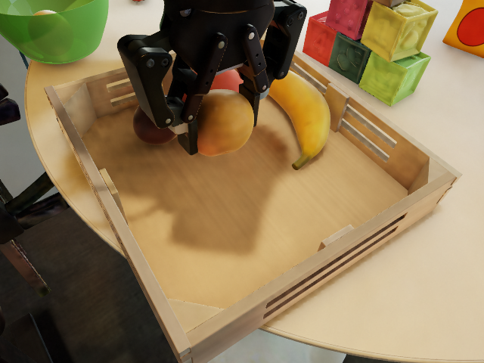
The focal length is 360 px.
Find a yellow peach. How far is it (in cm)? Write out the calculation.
Position in the image: (228, 120)
Opposite edges: (224, 89), (224, 154)
Apparent span = 154 - 89 = 65 px
Physical span ≈ 5.5 cm
Distance = focal length × physical span / apparent span = 360 × 5.5 / 65 = 30.5 cm
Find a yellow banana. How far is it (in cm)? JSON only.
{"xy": [314, 120], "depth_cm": 38.2}
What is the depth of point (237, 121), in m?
0.290
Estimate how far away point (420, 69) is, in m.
0.464
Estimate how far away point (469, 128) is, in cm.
45.0
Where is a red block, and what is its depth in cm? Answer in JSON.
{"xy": [318, 49], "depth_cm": 52.7}
